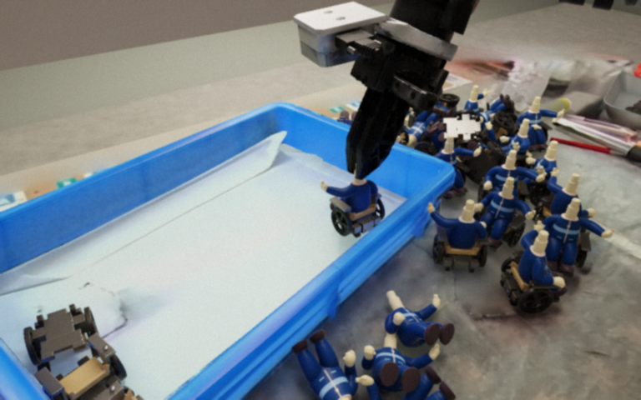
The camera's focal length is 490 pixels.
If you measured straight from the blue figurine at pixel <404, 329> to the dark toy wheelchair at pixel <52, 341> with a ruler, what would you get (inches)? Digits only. 9.1
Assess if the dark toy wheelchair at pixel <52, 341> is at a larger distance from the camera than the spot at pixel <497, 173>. No
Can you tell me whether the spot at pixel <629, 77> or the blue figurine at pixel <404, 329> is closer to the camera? blue figurine at pixel <404, 329>
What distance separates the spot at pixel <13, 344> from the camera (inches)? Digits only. 13.5
